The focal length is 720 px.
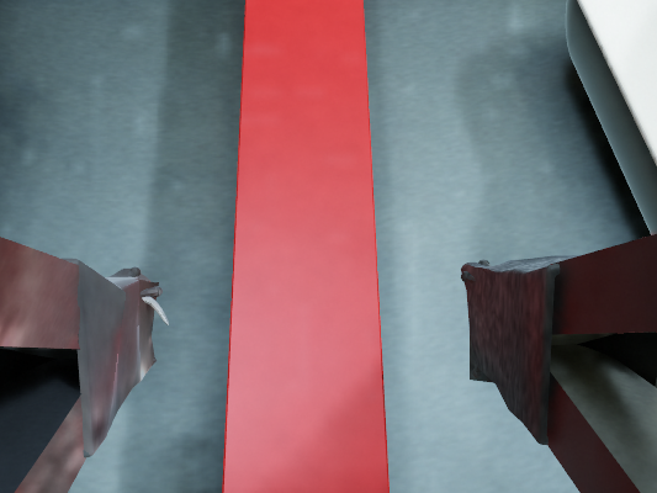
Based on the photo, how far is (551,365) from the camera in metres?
0.093

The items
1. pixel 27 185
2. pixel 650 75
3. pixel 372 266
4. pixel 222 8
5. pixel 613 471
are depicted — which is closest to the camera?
pixel 613 471

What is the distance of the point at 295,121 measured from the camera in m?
0.143

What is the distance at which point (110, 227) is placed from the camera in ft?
0.558

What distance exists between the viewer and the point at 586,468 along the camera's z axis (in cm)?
8.4

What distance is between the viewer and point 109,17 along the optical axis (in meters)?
0.200

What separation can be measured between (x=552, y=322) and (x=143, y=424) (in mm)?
93

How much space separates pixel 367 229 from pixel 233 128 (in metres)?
0.066

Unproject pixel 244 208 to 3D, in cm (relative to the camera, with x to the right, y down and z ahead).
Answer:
(-1.6, -0.7, 13.4)

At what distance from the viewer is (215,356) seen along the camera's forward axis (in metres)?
0.156

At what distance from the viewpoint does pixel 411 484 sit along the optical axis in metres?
0.146

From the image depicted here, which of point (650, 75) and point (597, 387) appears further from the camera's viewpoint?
point (650, 75)

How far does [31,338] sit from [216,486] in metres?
0.080

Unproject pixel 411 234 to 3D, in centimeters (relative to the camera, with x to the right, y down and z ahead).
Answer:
(2.0, -0.3, 17.2)

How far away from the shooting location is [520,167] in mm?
181

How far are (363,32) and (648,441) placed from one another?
0.104 meters

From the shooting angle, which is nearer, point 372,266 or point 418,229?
point 372,266

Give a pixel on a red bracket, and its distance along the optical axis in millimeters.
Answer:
(329, 436), 115 millimeters
